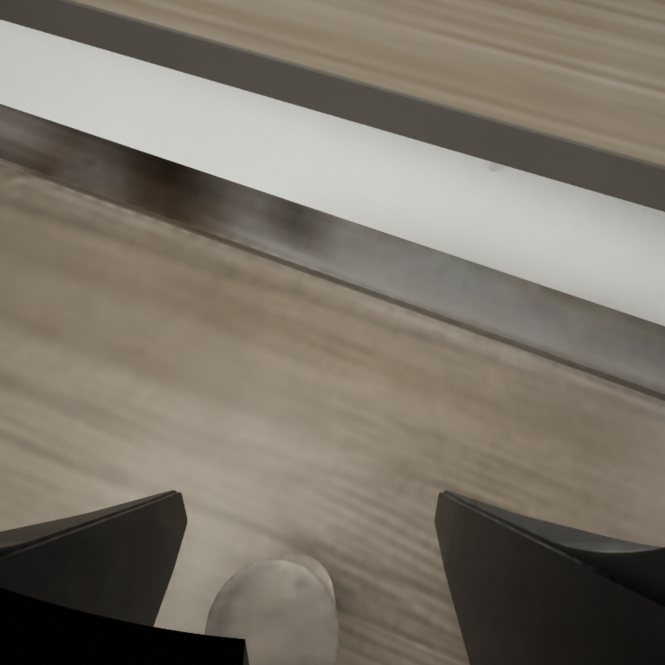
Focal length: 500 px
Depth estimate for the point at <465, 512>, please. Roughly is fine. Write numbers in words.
Ten centimetres.
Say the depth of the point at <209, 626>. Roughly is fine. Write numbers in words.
Eleven centimetres.
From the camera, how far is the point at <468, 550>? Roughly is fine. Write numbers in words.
Ten centimetres.
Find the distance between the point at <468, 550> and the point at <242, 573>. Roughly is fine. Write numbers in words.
Five centimetres.
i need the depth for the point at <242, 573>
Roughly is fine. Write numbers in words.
Eleven centimetres.
